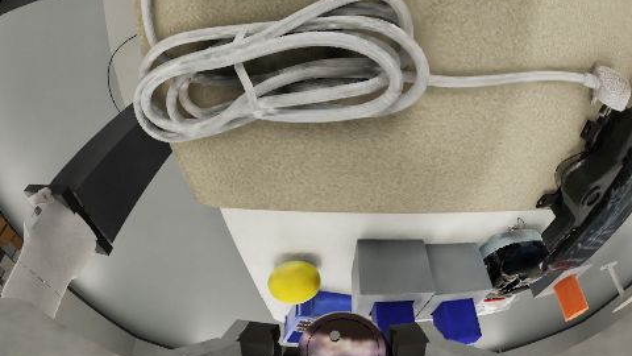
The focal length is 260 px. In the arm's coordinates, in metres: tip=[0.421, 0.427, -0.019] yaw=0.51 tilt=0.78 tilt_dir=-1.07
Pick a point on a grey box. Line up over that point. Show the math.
Grey box: at (400, 263)
Going straight down, the gripper lands at: (333, 323)
Offset right in the image: about 0.079 m
Offset up in the image: about -0.180 m (as if seen from straight overhead; perspective puts the point's pixel above the landing spot)
Image right, in the arm's axes = (cos(yaw), sin(yaw)) = (cos(0.51), sin(0.51)) = (0.873, 0.488)
Image up, in the arm's axes = (-sin(yaw), cos(yaw)) = (-0.488, 0.873)
Move = offset right * image right + offset up * image up = 0.079 * (0.873, 0.488) + (-0.180) * (-0.488, 0.873) = (0.157, -0.119) m
New position = tip + move = (0.421, 0.427) + (0.157, -0.119) = (0.578, 0.308) m
Length of the move = sqrt(0.157^2 + (-0.119)^2) = 0.197 m
Lined up already (within 0.02 m)? 0.197 >= 0.02, so no
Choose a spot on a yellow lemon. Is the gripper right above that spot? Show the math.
Yellow lemon: at (302, 280)
Going straight down, the gripper lands at: (333, 323)
Offset right in the image: about -0.044 m
Offset up in the image: about -0.215 m (as if seen from straight overhead; perspective puts the point's pixel above the landing spot)
Image right, in the arm's axes = (cos(yaw), sin(yaw)) = (cos(0.51), sin(0.51)) = (0.873, 0.488)
Image up, in the arm's axes = (-sin(yaw), cos(yaw)) = (-0.488, 0.873)
Move = offset right * image right + offset up * image up = -0.044 * (0.873, 0.488) + (-0.215) * (-0.488, 0.873) = (0.067, -0.209) m
New position = tip + move = (0.421, 0.427) + (0.067, -0.209) = (0.488, 0.218) m
Length of the move = sqrt(0.067^2 + (-0.209)^2) = 0.219 m
Lined up (within 0.02 m)? 0.219 >= 0.02, so no
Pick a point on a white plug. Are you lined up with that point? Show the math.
White plug: at (608, 85)
Going straight down, the gripper lands at: (333, 323)
Offset right in the image: about 0.208 m
Offset up in the image: about 0.077 m
Image right, in the arm's axes = (cos(yaw), sin(yaw)) = (cos(0.51), sin(0.51)) = (0.873, 0.488)
Image up, in the arm's axes = (-sin(yaw), cos(yaw)) = (-0.488, 0.873)
Move = offset right * image right + offset up * image up = 0.208 * (0.873, 0.488) + 0.077 * (-0.488, 0.873) = (0.144, 0.169) m
New position = tip + move = (0.421, 0.427) + (0.144, 0.169) = (0.565, 0.596) m
Length of the move = sqrt(0.144^2 + 0.169^2) = 0.222 m
Lined up (within 0.02 m)? 0.222 >= 0.02, so no
